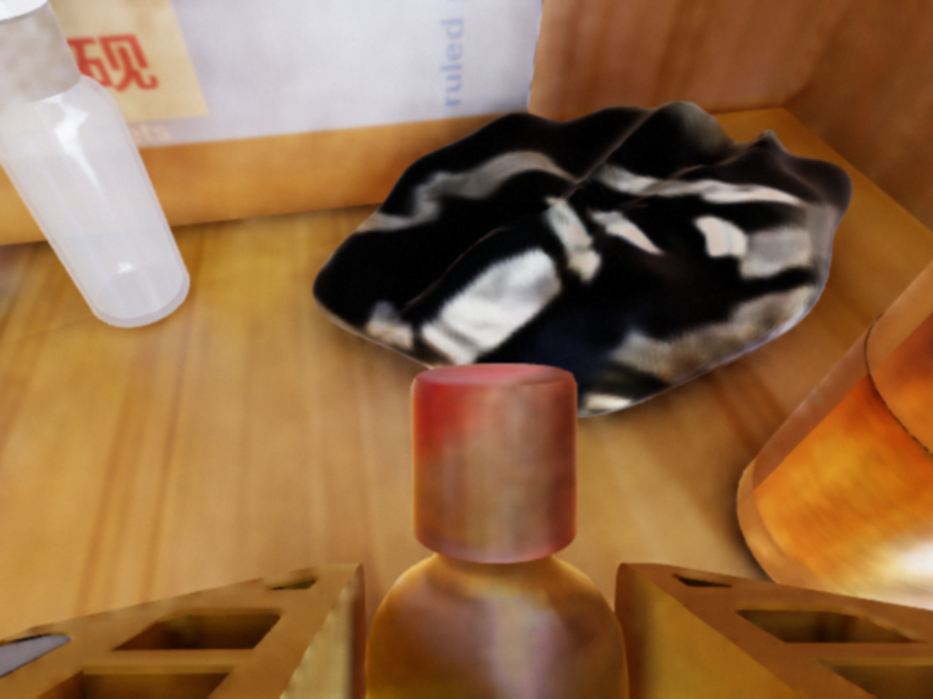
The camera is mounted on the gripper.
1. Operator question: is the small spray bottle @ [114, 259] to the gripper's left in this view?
Yes
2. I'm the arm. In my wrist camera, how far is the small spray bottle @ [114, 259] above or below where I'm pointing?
Up: 0.041 meters
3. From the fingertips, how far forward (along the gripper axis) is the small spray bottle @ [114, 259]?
0.081 meters
